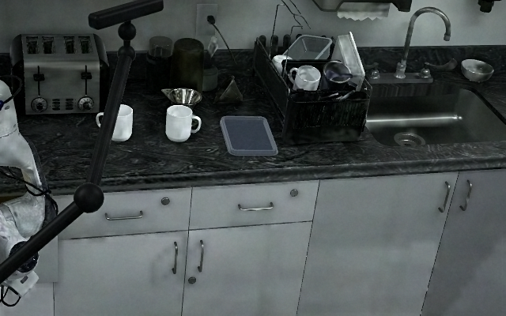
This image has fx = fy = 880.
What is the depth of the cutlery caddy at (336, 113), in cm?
281.4
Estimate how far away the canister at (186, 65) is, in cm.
282.7
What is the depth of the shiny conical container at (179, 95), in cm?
275.6
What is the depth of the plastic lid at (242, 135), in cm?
273.0
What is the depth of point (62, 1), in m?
2.809
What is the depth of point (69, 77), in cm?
266.8
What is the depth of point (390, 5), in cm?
313.9
